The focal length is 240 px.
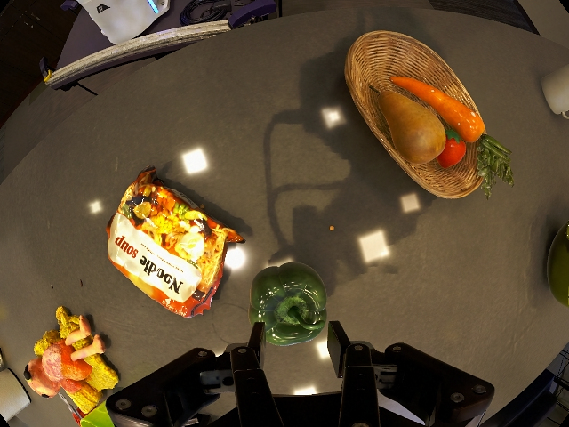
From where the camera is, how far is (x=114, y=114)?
27.7 cm

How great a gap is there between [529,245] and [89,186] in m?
0.767

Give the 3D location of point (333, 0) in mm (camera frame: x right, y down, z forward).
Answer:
(334, -1442, 1146)

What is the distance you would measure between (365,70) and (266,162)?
17.4 cm

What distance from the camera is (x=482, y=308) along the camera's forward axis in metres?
0.282

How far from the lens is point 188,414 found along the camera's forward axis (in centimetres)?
7.1

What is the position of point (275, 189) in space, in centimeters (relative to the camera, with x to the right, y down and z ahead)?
(-1.1, -2.9, 27.9)

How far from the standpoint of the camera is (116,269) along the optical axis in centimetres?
28.4

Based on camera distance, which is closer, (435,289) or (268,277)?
(268,277)

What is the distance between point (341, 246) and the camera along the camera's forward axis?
0.280 metres

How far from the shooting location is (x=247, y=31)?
272 millimetres

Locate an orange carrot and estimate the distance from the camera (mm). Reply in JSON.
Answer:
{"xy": [474, 131], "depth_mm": 208}

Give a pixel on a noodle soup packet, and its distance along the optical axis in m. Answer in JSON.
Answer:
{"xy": [188, 237], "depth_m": 0.247}

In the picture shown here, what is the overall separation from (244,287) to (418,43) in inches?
14.94

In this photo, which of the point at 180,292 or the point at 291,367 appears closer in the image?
the point at 180,292

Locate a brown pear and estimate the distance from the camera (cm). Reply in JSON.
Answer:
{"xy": [418, 125], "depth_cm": 21.2}

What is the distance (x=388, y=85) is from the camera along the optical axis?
268 millimetres

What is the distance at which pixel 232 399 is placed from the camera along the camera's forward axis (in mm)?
289

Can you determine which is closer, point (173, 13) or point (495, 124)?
point (495, 124)

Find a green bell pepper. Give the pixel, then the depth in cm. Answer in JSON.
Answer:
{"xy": [284, 318], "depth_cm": 20.6}

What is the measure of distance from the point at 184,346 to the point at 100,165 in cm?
29.5
